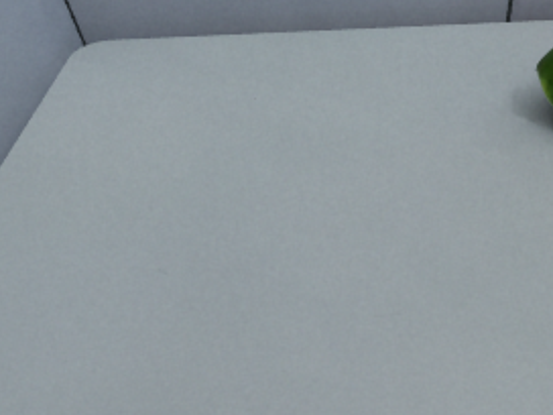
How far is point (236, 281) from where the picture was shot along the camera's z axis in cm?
34.9

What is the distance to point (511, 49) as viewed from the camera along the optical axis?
50.0 cm

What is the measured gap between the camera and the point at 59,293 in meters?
0.364

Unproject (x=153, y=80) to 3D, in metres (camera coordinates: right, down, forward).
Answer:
(-0.096, -0.103, 0.537)

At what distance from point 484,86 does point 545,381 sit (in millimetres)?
271

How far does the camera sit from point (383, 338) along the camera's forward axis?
301 millimetres

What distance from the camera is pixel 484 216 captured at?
1.170 ft

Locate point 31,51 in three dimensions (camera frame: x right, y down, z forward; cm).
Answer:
(-18.9, -12.0, 53.2)

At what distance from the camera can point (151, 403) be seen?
297 millimetres

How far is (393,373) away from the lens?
0.285 metres

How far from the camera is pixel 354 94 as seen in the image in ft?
1.575

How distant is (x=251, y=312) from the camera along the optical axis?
33.0 centimetres

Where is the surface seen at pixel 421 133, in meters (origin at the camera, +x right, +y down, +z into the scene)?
(0.111, -0.053, 0.430)
